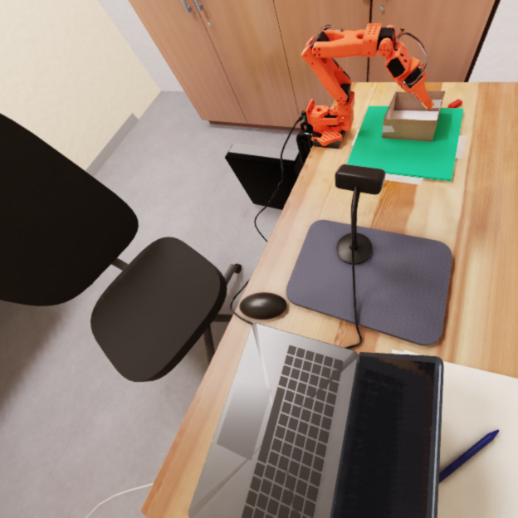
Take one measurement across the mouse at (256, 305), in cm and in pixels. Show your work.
Real size ~ 10.5 cm
Edge pixels: (239, 305), (287, 305)
Size in pixels = 287 - 239 = 48 px
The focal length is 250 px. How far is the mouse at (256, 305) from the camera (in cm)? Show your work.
Depth = focal length * real size / size in pixels = 250 * 10.5 / 48 = 54.7 cm
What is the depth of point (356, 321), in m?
0.465
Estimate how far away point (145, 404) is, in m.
1.254
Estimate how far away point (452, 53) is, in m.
1.064
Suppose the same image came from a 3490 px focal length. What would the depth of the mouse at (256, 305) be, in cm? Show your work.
Depth = focal length * real size / size in pixels = 3490 * 10.5 / 48 = 763.4 cm
